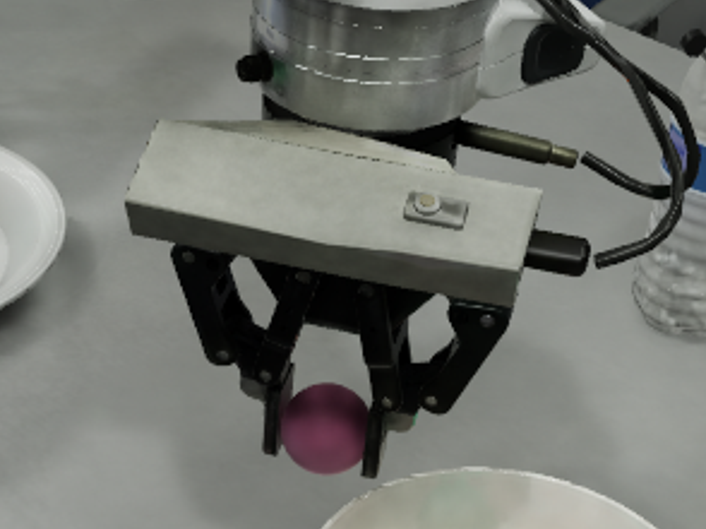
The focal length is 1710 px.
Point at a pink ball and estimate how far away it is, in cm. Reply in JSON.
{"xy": [308, 434], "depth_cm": 71.5}
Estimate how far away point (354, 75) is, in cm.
58.3
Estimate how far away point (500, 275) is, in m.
0.544
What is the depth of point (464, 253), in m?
0.545
